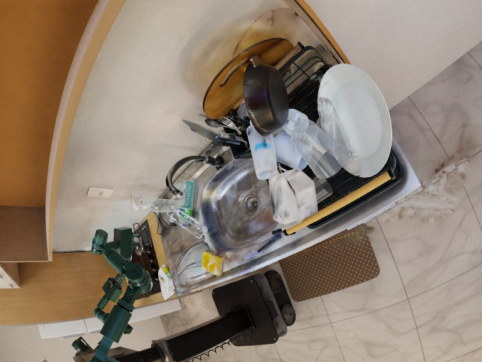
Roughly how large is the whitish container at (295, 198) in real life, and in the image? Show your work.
Physical size ≈ 12.8 cm
Opposite edges: (289, 170), (297, 224)
Size in pixels = √((297 − 289)² + (224 − 170)²) = 55 px
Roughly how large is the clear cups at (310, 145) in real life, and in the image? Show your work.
Physical size ≈ 14.5 cm
Opposite edges: (292, 131), (340, 169)
Size in pixels = √((340 − 292)² + (169 − 131)²) = 61 px
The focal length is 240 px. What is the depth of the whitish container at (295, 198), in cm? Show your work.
Depth = focal length × physical size ÷ size in pixels = 240 × 12.8 ÷ 55 = 55.9 cm
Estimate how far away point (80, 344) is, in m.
0.920
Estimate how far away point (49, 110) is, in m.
0.465
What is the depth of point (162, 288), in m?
1.136
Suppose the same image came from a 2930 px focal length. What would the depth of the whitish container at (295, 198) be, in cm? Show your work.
Depth = focal length × physical size ÷ size in pixels = 2930 × 12.8 ÷ 55 = 681.9 cm
